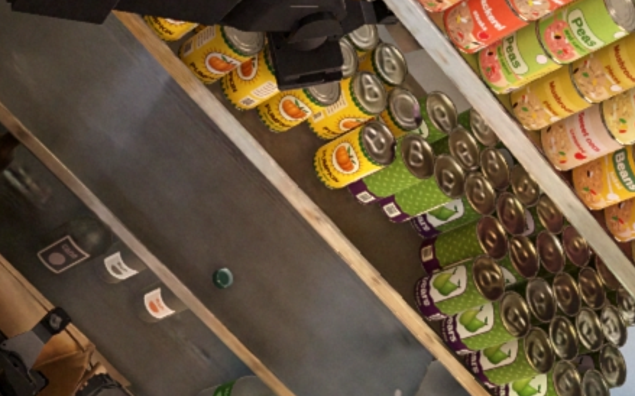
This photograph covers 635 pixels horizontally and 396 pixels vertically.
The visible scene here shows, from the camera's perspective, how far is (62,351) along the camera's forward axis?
147.6 centimetres

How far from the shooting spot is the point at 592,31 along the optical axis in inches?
37.72

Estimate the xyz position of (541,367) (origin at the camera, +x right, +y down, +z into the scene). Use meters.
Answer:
(0.266, 0.202, 1.298)

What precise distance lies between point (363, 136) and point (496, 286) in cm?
24.2

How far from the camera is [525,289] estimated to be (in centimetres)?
132.4

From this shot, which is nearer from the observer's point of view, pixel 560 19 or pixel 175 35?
pixel 560 19

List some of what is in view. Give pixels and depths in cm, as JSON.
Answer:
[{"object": "can", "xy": [569, 294], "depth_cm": 138.0}]

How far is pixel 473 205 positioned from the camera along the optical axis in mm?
1309

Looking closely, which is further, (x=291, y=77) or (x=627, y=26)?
(x=291, y=77)

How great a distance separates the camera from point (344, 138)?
1.261 meters

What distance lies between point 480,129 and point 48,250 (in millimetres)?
695

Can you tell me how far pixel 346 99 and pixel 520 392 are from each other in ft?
1.376

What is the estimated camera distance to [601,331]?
1399mm

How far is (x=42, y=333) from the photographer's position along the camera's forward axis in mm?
1370

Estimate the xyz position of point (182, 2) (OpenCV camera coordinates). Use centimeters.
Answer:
(-11.3, -16.5, 92.8)

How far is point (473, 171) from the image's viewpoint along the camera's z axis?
4.427 feet

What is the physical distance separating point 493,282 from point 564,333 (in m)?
0.132
